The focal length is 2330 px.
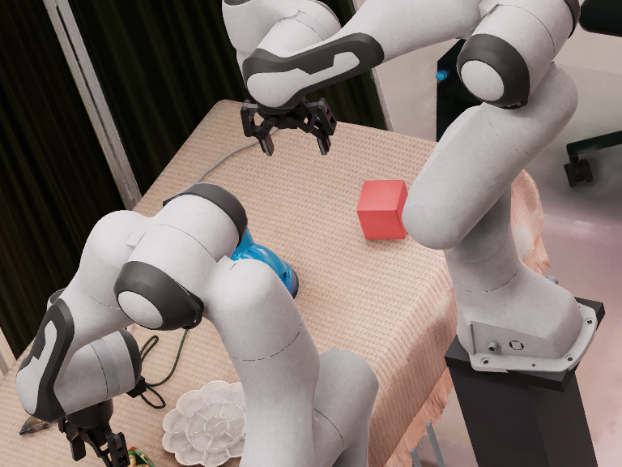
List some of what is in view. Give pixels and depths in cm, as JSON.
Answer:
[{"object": "red cube block", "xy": [386, 220], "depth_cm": 389.7}]

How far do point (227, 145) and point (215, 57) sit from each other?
24.8 cm

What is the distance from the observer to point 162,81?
438.1 centimetres

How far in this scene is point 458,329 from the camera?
3.688 m

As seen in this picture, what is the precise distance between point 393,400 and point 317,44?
2.318ft

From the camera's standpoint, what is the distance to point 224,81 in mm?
4420

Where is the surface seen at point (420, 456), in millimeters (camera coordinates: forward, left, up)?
(4503, -212, -431)

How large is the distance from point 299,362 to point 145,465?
0.639 m

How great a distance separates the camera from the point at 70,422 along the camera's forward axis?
350.0 cm

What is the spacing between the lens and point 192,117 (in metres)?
4.453

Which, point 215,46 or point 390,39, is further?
point 215,46

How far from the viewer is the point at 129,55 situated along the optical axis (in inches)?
170.32

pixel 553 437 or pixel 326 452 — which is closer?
pixel 326 452

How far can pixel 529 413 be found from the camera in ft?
12.175

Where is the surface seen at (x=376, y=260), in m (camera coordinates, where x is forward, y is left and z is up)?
(3.902, -0.109, -0.045)

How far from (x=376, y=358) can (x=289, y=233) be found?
357mm

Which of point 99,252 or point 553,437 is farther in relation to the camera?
point 553,437

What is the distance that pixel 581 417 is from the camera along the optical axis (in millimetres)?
3878
